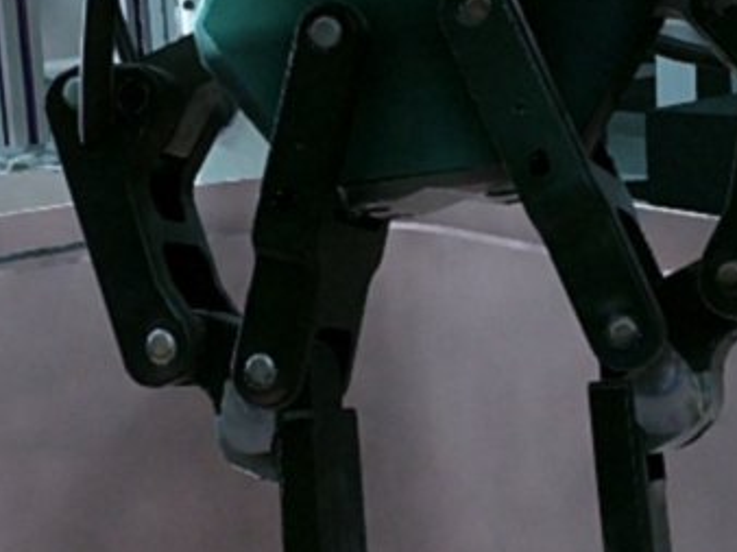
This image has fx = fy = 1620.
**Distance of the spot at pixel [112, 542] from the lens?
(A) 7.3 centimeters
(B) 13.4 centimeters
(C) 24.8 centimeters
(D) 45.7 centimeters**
(D)

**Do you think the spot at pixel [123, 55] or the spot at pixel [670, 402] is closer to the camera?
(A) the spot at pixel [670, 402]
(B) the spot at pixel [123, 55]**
(A)

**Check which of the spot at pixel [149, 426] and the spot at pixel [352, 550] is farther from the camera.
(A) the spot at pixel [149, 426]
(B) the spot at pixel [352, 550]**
(A)

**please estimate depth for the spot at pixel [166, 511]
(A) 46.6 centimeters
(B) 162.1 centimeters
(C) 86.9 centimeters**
(A)

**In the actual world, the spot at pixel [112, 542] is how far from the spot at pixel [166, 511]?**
1.8 centimeters.

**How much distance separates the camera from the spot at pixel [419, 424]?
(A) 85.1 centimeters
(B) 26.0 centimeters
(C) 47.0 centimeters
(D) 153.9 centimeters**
(C)

